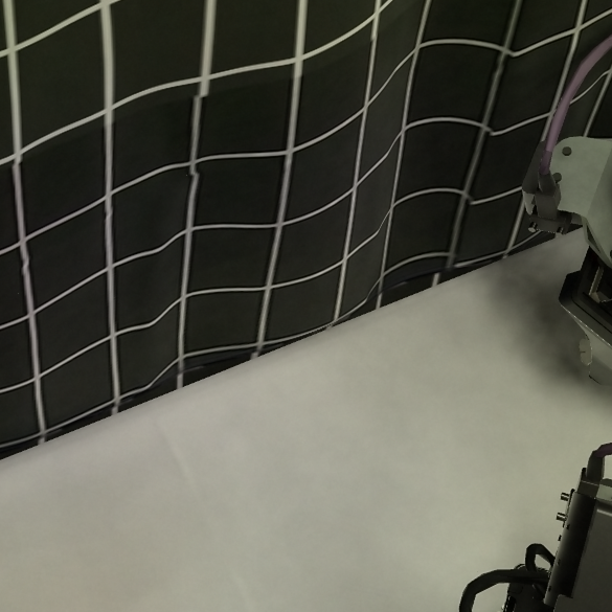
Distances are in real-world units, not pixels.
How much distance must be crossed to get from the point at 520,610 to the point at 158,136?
32.2 cm

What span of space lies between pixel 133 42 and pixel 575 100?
36.3cm

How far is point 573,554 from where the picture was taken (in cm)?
108.5

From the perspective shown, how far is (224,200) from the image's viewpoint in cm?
122.6

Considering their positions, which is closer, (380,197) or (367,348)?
(380,197)

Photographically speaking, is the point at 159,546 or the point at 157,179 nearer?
the point at 157,179

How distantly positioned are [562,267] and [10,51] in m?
0.556

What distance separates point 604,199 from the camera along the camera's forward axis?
127.9cm

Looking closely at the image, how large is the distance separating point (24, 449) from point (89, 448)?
0.043m

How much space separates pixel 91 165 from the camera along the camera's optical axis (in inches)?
44.27

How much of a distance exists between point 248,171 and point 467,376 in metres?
0.279

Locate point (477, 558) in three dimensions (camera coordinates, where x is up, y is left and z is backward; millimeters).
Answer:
(-155, -106, -1346)

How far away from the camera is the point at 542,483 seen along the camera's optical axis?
4.509ft

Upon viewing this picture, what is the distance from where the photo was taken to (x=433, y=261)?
144.9cm

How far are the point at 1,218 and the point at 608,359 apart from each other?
0.422m

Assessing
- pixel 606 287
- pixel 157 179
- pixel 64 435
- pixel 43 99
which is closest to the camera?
pixel 43 99

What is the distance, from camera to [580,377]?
1415 mm

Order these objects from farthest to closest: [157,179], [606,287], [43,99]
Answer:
1. [606,287]
2. [157,179]
3. [43,99]

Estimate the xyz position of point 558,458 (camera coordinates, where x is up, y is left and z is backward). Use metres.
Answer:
(-0.097, -0.160, -1.384)

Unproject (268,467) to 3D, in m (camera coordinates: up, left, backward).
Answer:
(-0.101, 0.024, -1.367)

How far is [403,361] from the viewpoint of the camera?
1.412m

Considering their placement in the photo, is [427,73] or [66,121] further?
[427,73]

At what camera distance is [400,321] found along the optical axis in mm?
1427
